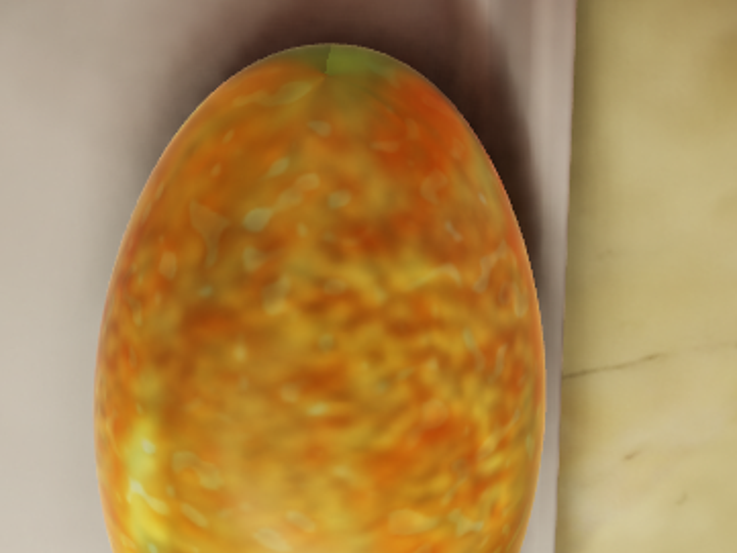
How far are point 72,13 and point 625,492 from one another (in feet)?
0.41

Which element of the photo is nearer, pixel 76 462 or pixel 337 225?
pixel 337 225

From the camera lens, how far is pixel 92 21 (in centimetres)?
13.1

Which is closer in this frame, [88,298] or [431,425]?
[431,425]

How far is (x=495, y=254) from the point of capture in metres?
0.12

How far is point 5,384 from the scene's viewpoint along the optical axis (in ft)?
0.51

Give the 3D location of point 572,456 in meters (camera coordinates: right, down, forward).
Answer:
(0.036, 0.032, 0.173)

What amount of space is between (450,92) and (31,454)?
9.3cm

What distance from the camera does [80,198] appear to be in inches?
5.62

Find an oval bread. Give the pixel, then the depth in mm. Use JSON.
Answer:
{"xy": [297, 288], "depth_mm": 109}

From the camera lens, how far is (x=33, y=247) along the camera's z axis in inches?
5.75

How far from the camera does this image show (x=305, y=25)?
133 millimetres

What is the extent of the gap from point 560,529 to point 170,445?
0.09 metres

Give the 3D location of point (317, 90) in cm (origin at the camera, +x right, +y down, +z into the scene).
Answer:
(-0.6, -2.2, 11.3)

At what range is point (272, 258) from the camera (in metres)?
0.11

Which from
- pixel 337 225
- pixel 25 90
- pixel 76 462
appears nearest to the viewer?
pixel 337 225

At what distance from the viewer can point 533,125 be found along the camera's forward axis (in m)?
0.13
